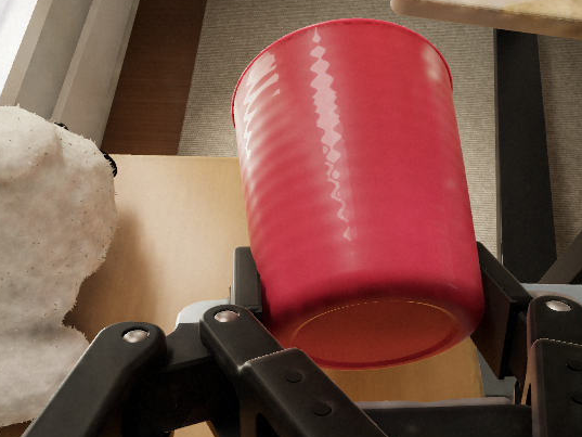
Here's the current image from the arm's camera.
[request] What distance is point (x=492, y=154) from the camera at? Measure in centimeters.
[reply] 126.9cm
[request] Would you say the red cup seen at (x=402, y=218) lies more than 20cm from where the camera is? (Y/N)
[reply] N
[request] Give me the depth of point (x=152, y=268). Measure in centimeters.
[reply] 23.5cm
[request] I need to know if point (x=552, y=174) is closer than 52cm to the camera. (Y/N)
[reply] N
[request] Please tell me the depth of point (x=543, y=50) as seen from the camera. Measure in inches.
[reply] 57.0in
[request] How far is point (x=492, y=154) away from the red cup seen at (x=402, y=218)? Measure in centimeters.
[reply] 121.7cm
